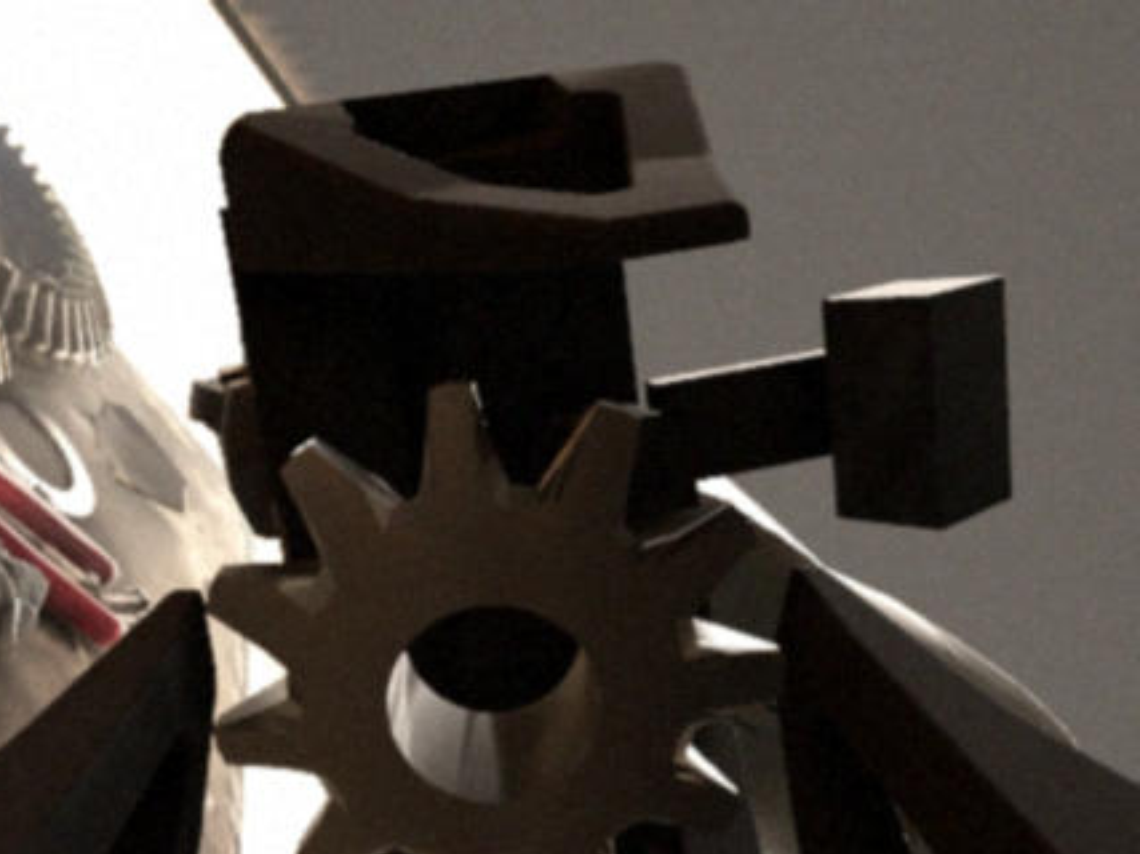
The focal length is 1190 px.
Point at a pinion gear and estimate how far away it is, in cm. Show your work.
Pixel: (487, 540)
Endpoints: (409, 853), (599, 400)
Size in pixels = √((599 − 409)² + (853 − 400)²) = 491 px
True size ≈ 5.0 cm
Distance from the camera = focal length × true size / size in pixels = 1190 × 5.0 / 491 = 12.1 cm
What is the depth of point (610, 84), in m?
0.162
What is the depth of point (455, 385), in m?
0.117
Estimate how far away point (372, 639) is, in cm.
11.5
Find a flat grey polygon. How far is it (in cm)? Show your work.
Pixel: (169, 484)
Endpoints: (101, 411), (177, 512)
Size in pixels = √((177 − 101)² + (512 − 411)²) = 126 px
True size ≈ 7.3 cm
Distance from the camera = focal length × true size / size in pixels = 1190 × 7.3 / 126 = 68.9 cm
